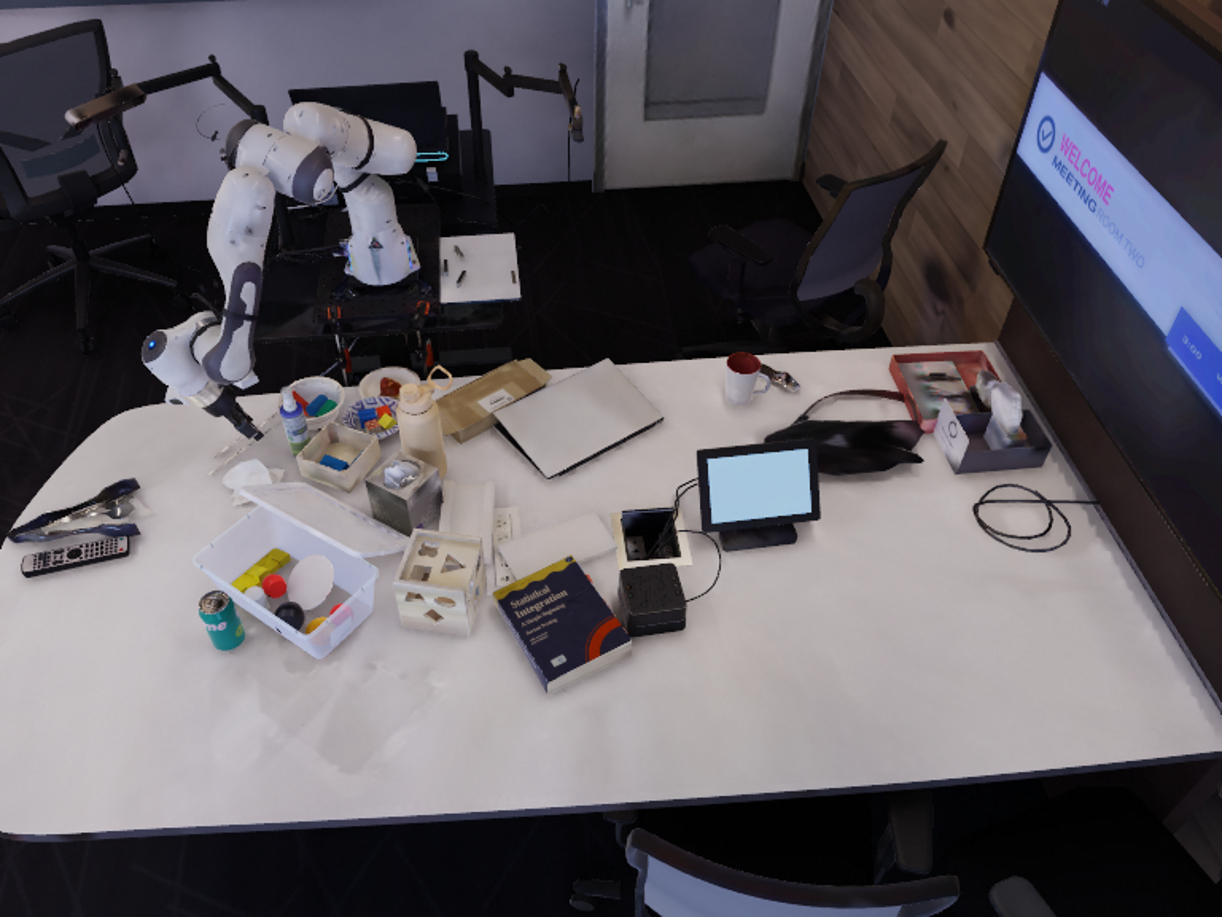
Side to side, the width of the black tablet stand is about 0.26 metres.
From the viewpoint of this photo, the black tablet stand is 2.09 metres away.
